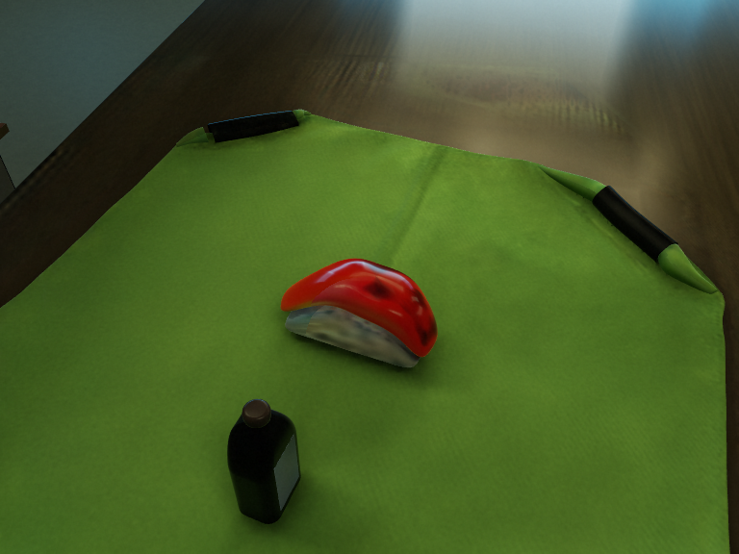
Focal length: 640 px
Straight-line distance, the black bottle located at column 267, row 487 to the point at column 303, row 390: 2.3 in.
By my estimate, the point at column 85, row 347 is 10.0 in from the camera.
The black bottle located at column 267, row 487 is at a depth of 7.4 in.
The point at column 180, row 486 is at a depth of 8.4 in.
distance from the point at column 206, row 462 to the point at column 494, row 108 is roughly 11.1 in
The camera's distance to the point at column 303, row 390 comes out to 9.5 in.
